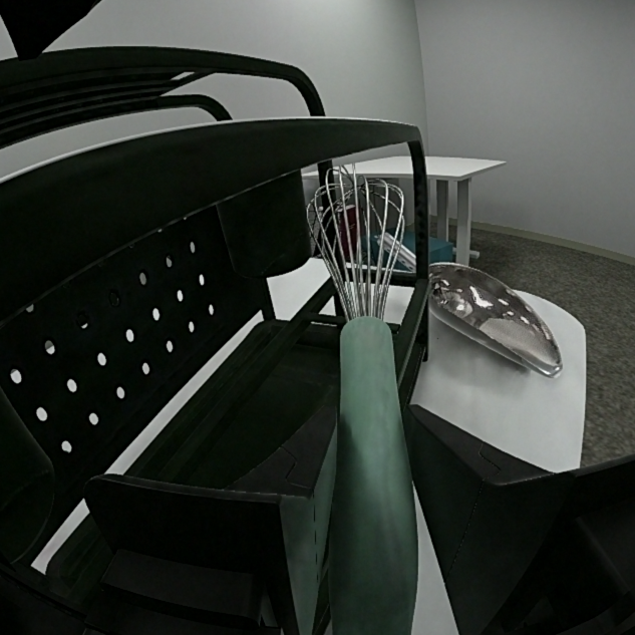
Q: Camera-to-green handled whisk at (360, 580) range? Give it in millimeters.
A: 62mm
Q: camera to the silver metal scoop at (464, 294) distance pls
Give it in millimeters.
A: 380mm
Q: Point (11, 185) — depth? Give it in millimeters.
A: 18mm
